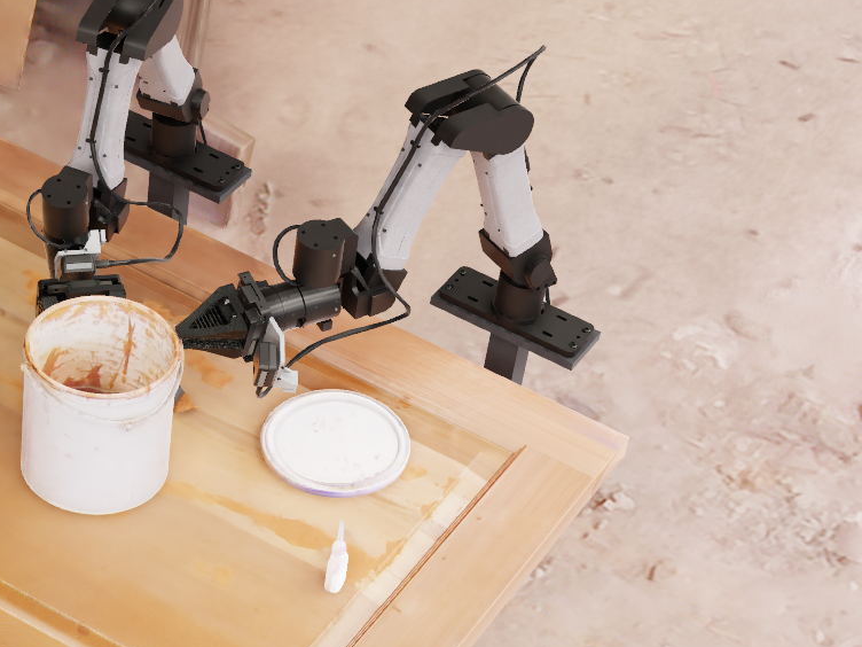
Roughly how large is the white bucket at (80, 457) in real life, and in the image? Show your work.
Physical size ≈ 25.7 cm
Edges: (87, 513), (109, 296)
Size in pixels = √((109 − 87)² + (513 − 296)²) = 218 px
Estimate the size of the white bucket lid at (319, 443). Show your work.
Physical size ≈ 18.4 cm
Edges: (260, 443), (410, 443)
Size in pixels = 410 − 260 = 150 px
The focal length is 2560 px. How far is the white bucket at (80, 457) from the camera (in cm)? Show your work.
Depth = focal length × physical size / size in pixels = 2560 × 25.7 / 218 = 301.8 cm
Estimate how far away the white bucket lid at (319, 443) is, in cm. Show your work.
Depth = focal length × physical size / size in pixels = 2560 × 18.4 / 150 = 314.0 cm
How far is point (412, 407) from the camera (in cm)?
321.3
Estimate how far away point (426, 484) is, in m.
3.100
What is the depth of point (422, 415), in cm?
320.2
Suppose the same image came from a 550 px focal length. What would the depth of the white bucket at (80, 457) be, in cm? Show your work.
Depth = focal length × physical size / size in pixels = 550 × 25.7 / 218 = 64.8 cm
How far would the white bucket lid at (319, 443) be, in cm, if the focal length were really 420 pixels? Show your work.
Depth = focal length × physical size / size in pixels = 420 × 18.4 / 150 = 51.5 cm
